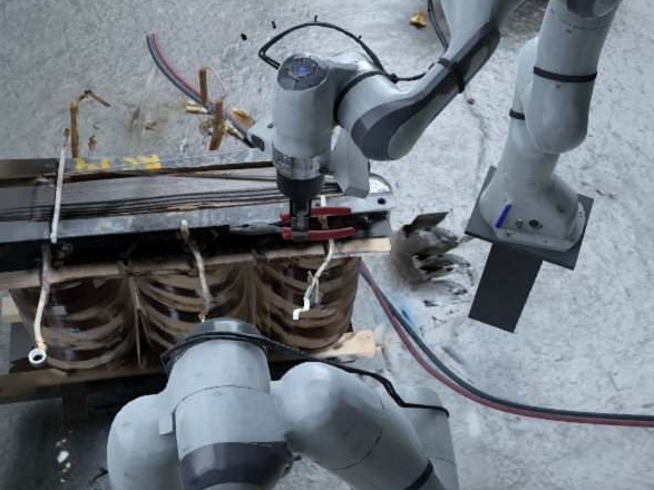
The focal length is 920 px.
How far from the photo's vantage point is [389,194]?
5.567ft

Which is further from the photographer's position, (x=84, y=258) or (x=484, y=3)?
(x=84, y=258)

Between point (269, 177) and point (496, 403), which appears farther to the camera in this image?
point (496, 403)

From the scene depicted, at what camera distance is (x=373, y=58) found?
4.349 ft

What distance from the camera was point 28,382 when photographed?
191.5 cm

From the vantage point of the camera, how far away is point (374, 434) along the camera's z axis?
104.7 centimetres

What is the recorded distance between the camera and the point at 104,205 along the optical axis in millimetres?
1641

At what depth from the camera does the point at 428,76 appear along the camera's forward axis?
1269 millimetres

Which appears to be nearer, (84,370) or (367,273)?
(84,370)

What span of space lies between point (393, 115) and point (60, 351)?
3.120ft

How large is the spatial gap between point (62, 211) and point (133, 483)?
713 millimetres

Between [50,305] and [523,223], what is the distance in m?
0.939

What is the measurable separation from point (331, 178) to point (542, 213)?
0.454 m

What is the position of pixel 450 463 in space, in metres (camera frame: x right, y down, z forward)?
(0.162, 0.286, 1.199)

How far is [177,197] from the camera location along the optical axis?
5.436 feet

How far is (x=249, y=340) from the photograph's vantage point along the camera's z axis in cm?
103.4

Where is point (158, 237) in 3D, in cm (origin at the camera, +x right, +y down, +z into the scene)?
(-30.7, -1.3, 169.0)

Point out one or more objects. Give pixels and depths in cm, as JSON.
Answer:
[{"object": "red handled pliers", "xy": [271, 225], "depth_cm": 152.8}]
